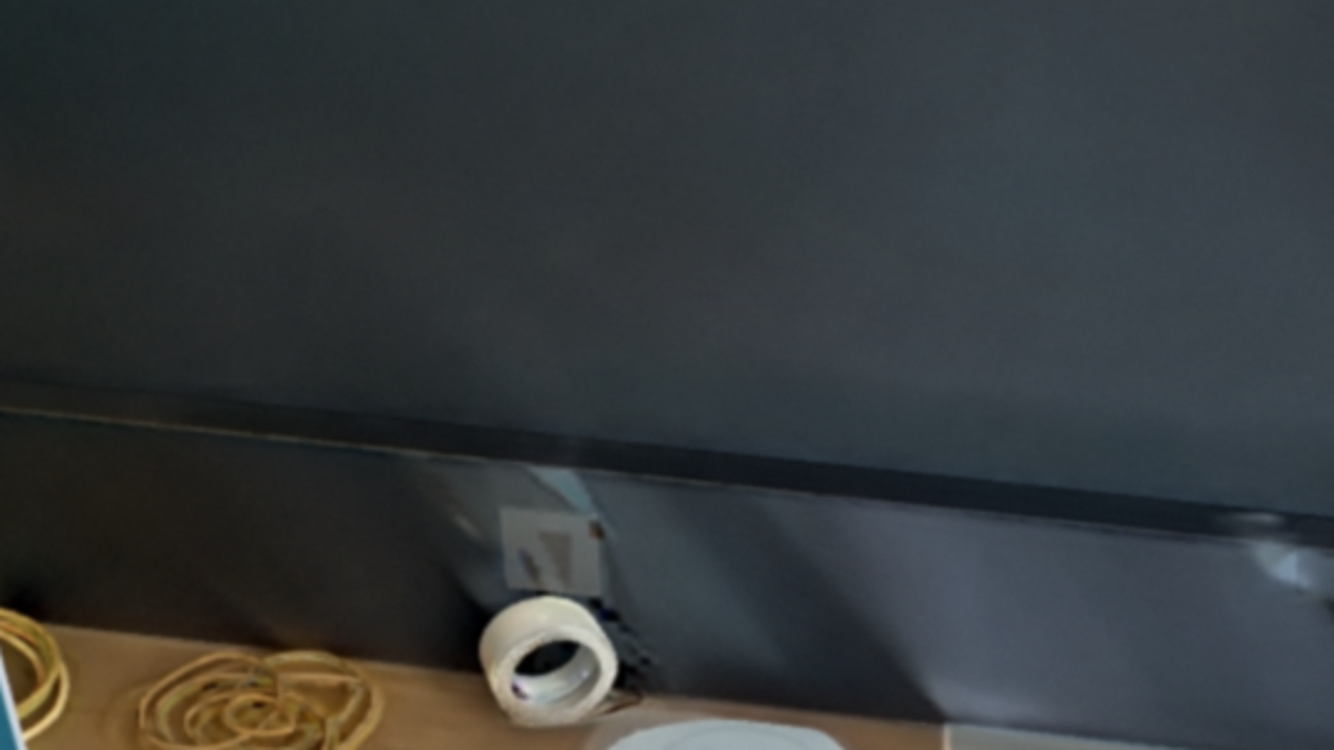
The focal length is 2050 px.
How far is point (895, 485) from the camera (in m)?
0.494
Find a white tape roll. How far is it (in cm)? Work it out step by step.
Location: (594, 661)
Opposite edges: (519, 602), (576, 717)
Apparent size = sqrt((576 - 519)^2 + (717 - 602)^2) = 128 px
True size ≈ 3.3 cm
Depth = focal length * true size / apparent size = 2050 * 3.3 / 128 = 52.9 cm
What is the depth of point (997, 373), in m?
0.499
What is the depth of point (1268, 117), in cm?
45.2
